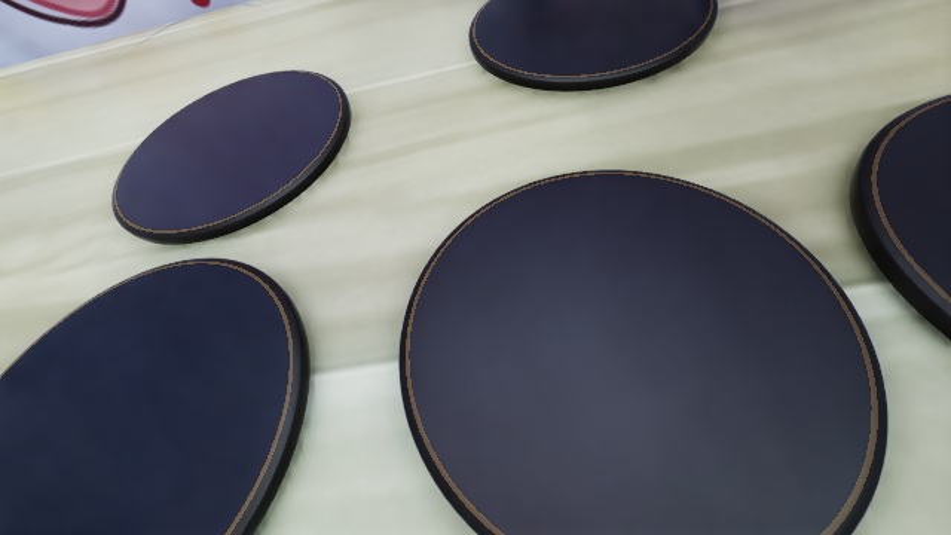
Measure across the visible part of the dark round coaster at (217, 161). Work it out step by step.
Actual size ≈ 10.9 cm
Edge pixels: (114, 216), (348, 99)
Size in pixels = √((348 − 114)² + (216 − 99)²) = 262 px
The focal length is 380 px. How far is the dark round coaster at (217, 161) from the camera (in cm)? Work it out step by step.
Distance = focal length × actual size ÷ size in pixels = 380 × 10.9 ÷ 262 = 15.8 cm
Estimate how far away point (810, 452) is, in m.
0.074
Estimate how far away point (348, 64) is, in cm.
20.5
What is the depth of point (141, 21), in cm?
29.0
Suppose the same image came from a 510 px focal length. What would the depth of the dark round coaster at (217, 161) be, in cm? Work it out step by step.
Distance = focal length × actual size ÷ size in pixels = 510 × 10.9 ÷ 262 = 21.2 cm
